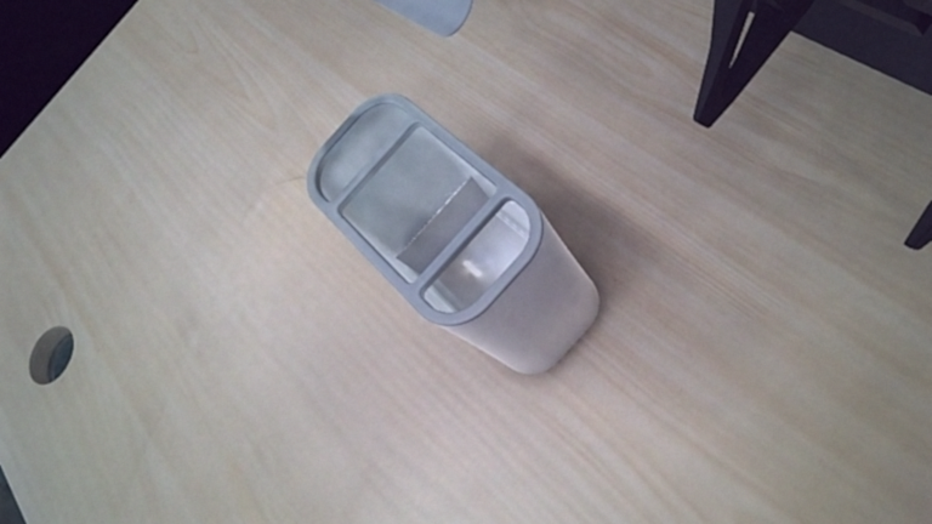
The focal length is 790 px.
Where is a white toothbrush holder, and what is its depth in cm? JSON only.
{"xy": [445, 225], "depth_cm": 49.6}
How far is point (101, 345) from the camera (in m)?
0.628
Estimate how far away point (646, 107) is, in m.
0.500
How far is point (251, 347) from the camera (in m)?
0.563
